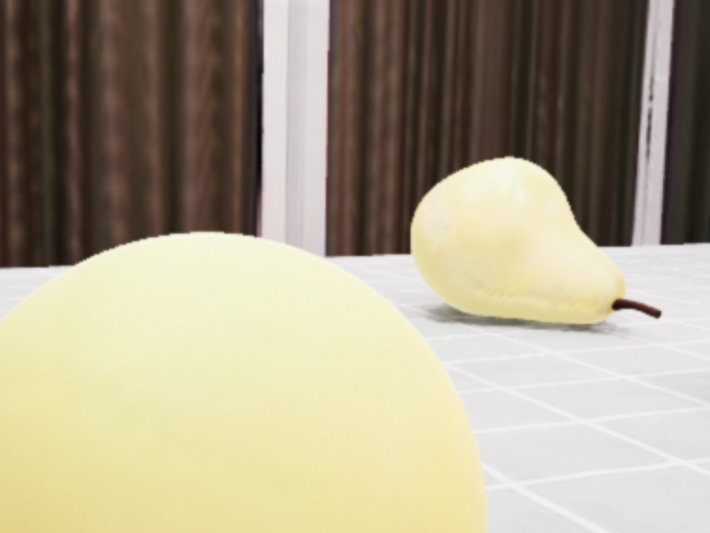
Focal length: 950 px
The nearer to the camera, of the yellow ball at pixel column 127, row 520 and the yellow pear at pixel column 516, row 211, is the yellow ball.
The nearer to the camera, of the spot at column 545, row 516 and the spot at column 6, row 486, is the spot at column 6, row 486.
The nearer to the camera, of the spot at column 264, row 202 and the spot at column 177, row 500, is the spot at column 177, row 500.
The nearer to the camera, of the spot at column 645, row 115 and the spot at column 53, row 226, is the spot at column 53, row 226.
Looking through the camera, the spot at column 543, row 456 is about 23cm away.
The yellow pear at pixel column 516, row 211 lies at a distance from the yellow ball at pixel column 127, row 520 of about 34cm.
